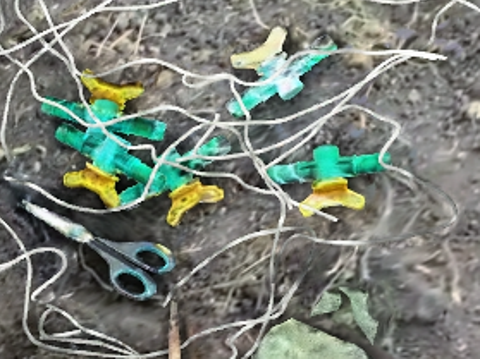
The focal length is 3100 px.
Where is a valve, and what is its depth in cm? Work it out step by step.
Location: (181, 196)
Opposite edges: (167, 221), (185, 170)
Size in the image = sqrt((185 - 167)**2 + (221 - 170)**2) = 54 px
Real size ~ 4.3 cm
Distance from the camera = focal length * real size / size in the image = 3100 * 4.3 / 54 = 246.9 cm
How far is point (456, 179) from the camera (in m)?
2.443
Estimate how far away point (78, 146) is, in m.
2.471
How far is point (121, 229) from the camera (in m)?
2.455
